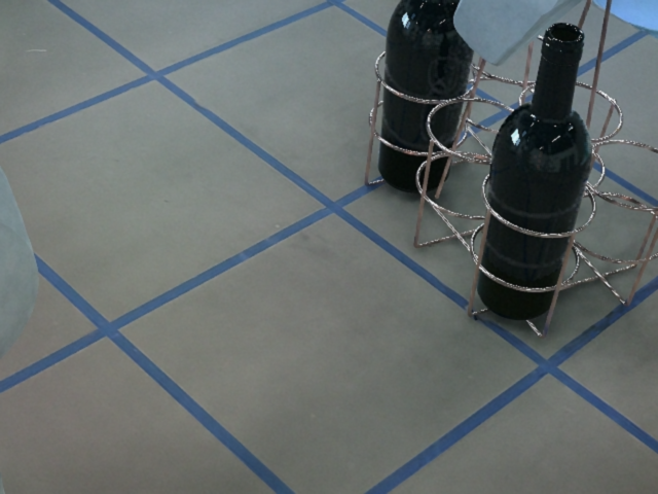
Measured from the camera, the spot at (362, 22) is 1.33 meters away.
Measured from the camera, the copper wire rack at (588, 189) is 0.97 meters away.
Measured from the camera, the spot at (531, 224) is 0.94 meters away.
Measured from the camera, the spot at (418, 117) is 1.06 meters away.
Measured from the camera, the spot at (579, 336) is 1.02 meters away.
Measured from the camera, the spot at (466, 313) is 1.02 meters away.
